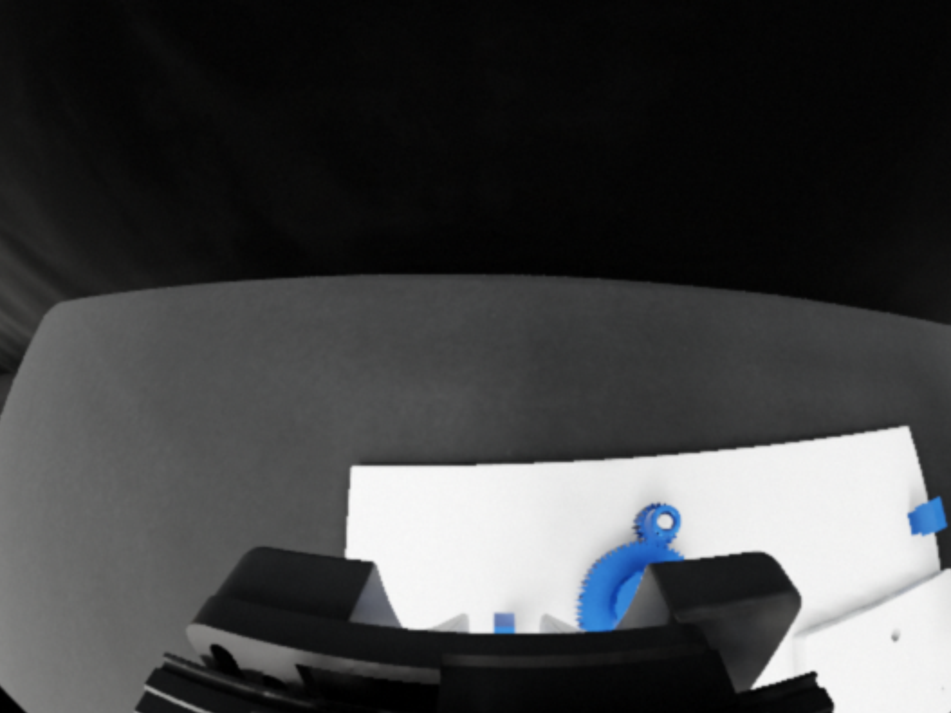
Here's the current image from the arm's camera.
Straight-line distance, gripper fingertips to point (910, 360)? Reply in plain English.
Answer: Measured at the fingertips, my distance to point (910, 360) is 38.7 cm.
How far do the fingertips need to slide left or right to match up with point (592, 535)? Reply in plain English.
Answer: I need to move sideways to line up with point (592, 535), and the move is 4.3 cm to the right.
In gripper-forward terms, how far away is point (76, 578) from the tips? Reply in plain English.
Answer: The forward offset of point (76, 578) from the gripper's fingertips along the gripper's axis is 1.1 cm.
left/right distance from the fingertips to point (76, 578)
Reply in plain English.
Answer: The side-to-side move that centers the gripper on point (76, 578) is 28.9 cm to the left.
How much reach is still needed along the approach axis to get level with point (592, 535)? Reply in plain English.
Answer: Along the tool axis, point (592, 535) sits beyond the tool tip by 6.0 cm.
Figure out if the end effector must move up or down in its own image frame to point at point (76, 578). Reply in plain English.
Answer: To line up on point (76, 578), the camera view shows the gripper should go down.
